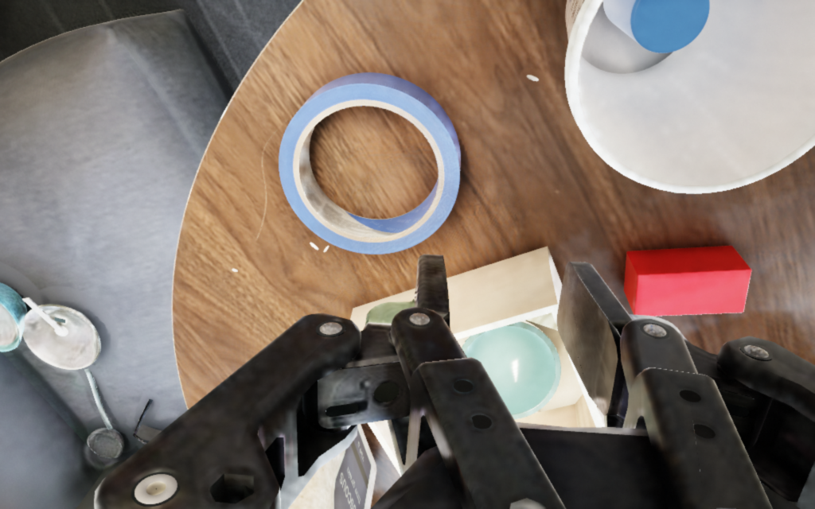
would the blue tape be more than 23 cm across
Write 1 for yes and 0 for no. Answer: 0
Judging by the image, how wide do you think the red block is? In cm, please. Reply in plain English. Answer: The real width of the red block is roughly 3.9 cm.
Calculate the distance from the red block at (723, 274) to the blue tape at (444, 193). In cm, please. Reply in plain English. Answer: The estimated distance from the blue tape at (444, 193) to the red block at (723, 274) is 15.9 cm.
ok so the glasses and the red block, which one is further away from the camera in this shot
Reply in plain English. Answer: Looking at the glasses and the red block, the one further back is the glasses.
